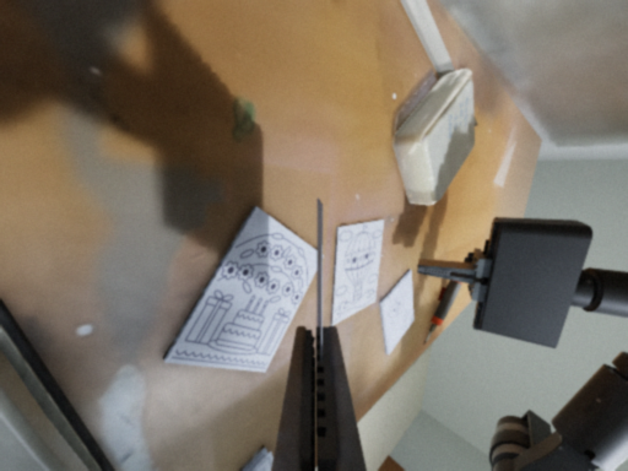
How far off is the white birthday cake card at (241, 299) from whoever took this picture (centimetres)?

19.1cm

Please compute the straight-line distance between the off-white scrap at (502, 178) and the white birthday cake card at (241, 299). In centimetres, please.

89.8cm

What is the true 3D distance from the surface at (214, 321) to the surface at (541, 449) (centimetres)?

47.4cm

Depth to the off-white scrap at (502, 178), please. In centimetres, please.

76.5cm

From this vantage point, how far off is the surface at (541, 449) (centimetres)?

33.2cm

